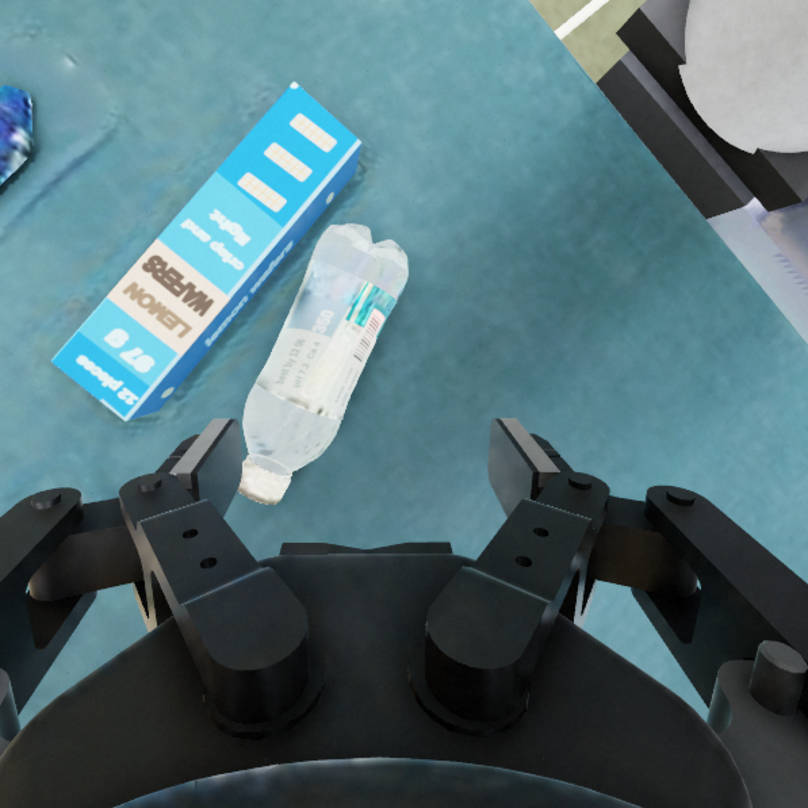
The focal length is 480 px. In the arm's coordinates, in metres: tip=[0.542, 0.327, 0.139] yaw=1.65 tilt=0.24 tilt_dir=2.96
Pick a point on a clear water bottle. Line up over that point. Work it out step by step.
Clear water bottle: pixel (275, 433)
Going straight down, the gripper lands at: (350, 396)
Gap right in the picture ≈ -0.042 m
Gap up in the picture ≈ -0.018 m
Picture right, in the arm's axes = (cos(yaw), sin(yaw)) = (cos(1.65), sin(1.65)) = (-0.079, 0.997)
Picture up, in the arm's axes = (-sin(yaw), cos(yaw)) = (-0.997, -0.079)
Move = gap right × picture right + gap up × picture up = -0.042 × (-0.079, 0.997) + (-0.018) × (-0.997, -0.079) = (0.021, -0.040) m
Target = tip + move = (0.542, 0.327) + (0.021, -0.040) = (0.563, 0.287) m
Distance to move = √(0.021² + (-0.040)²) = 0.045 m
Lined up before the move (within 0.02 m)? 0.045 ≥ 0.02, so no
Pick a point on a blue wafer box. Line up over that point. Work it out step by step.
Blue wafer box: pixel (278, 177)
Going straight down, the gripper lands at: (350, 396)
Gap right in the picture ≈ -0.041 m
Gap up in the picture ≈ 0.127 m
Picture right, in the arm's axes = (cos(yaw), sin(yaw)) = (cos(1.65), sin(1.65)) = (-0.079, 0.997)
Picture up, in the arm's axes = (-sin(yaw), cos(yaw)) = (-0.997, -0.079)
Move = gap right × picture right + gap up × picture up = -0.041 × (-0.079, 0.997) + 0.127 × (-0.997, -0.079) = (-0.123, -0.051) m
Target = tip + move = (0.542, 0.327) + (-0.123, -0.051) = (0.419, 0.276) m
Distance to move = √((-0.123)² + (-0.051)²) = 0.133 m
Lined up before the move (within 0.02 m)? 0.133 ≥ 0.02, so no
